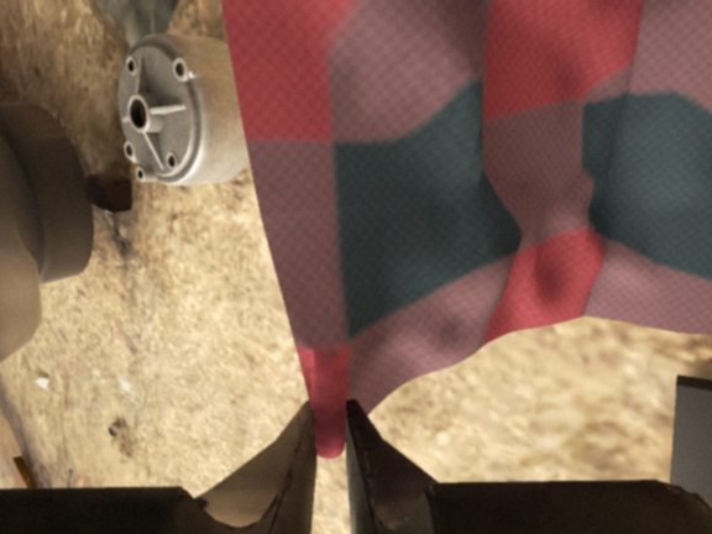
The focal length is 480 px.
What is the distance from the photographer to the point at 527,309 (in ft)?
0.657

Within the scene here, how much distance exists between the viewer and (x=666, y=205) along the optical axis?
0.201m

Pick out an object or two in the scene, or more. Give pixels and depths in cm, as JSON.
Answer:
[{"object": "flanged metal housing", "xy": [33, 230], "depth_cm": 46.9}, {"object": "small dark block", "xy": [116, 189], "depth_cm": 42.9}]

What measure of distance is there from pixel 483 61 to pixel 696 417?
17.8 centimetres

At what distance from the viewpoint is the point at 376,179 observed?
0.149m

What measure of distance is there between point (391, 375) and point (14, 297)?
1.173 ft

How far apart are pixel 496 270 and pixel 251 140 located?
9.0cm

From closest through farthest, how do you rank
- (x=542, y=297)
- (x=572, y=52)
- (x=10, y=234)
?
(x=572, y=52) → (x=542, y=297) → (x=10, y=234)

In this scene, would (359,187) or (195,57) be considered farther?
(195,57)

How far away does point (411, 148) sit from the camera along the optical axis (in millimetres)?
151

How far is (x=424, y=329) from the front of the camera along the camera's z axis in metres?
0.165

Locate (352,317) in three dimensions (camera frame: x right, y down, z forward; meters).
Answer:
(-0.001, 0.015, 0.146)

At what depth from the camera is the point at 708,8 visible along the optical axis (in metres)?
0.163

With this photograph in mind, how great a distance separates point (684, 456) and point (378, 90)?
0.212m

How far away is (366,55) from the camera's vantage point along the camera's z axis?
0.135 metres

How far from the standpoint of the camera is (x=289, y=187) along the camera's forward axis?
0.136m

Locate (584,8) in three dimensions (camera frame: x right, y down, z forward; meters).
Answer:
(0.079, -0.089, 0.167)

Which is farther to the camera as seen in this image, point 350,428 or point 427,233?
point 427,233
